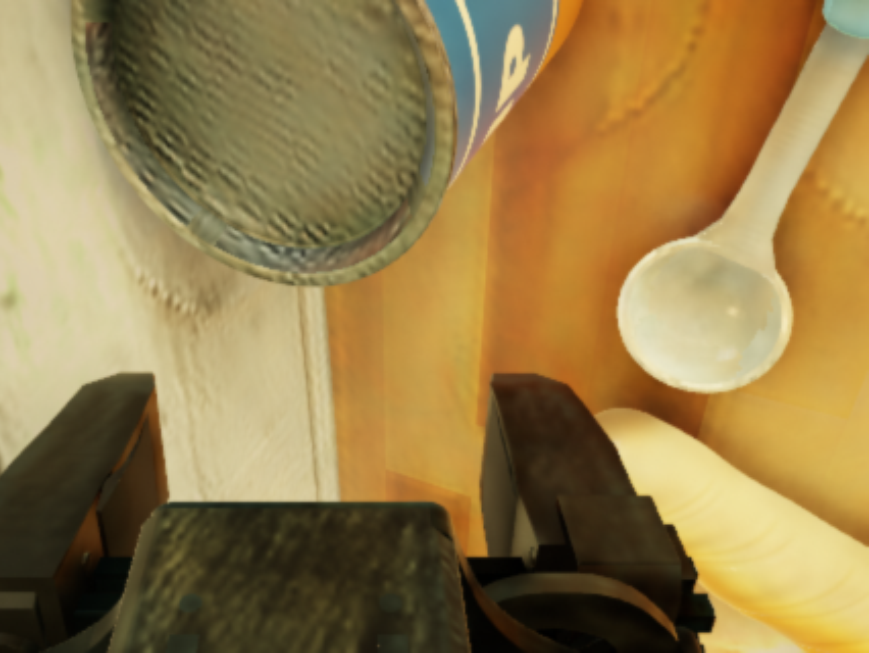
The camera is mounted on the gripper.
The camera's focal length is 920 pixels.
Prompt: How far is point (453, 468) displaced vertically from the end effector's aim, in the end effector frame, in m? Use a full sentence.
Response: The vertical component of point (453, 468)'s offset from the gripper axis, in the wrist image, is 0.092 metres down.

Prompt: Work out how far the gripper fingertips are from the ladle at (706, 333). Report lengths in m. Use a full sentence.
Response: The straight-line distance between the gripper tips and the ladle is 0.104 metres.

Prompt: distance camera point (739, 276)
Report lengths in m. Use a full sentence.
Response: Judging by eye, point (739, 276) is 0.206 metres from the camera.

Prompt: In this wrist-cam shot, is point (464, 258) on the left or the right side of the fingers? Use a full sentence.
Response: To line up with point (464, 258), the gripper must shift right.

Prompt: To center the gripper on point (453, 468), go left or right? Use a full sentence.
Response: To line up with point (453, 468), the gripper must shift right.

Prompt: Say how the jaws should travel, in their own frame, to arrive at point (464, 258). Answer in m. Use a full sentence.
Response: Move the gripper 0.035 metres right, 0.014 metres down and 0.088 metres forward.

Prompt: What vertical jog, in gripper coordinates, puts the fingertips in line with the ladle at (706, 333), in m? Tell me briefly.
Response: The gripper should go 0.016 metres down.

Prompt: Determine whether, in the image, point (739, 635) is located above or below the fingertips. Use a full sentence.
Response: In the image, point (739, 635) is below the fingertips.

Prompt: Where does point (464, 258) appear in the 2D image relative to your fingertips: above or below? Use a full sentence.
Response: Point (464, 258) appears above the fingertips in the 2D image.

